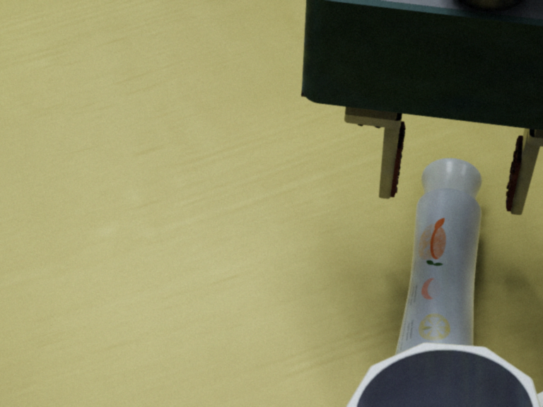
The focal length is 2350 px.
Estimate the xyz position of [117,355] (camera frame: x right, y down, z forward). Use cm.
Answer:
(-7.6, 7.5, 116.2)

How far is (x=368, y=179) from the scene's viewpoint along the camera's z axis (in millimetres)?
1233

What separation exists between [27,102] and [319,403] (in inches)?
10.67

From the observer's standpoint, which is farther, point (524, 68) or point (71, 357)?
point (71, 357)

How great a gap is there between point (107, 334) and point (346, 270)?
12.5 centimetres

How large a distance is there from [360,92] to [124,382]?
201mm

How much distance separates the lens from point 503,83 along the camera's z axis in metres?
1.037

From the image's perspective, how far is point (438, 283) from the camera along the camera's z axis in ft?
3.717

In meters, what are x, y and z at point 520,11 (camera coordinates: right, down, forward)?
(0.106, -0.082, 1.006)

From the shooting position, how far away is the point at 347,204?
4.007ft

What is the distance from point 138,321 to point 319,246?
102mm

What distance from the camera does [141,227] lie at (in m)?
1.221

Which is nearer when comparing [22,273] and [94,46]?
[22,273]

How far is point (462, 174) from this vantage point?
1189mm

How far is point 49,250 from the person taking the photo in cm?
121.4

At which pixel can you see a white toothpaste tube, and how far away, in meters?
(435, 319), 1.118 meters

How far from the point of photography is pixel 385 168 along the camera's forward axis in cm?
111.8

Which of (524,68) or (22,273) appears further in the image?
(22,273)
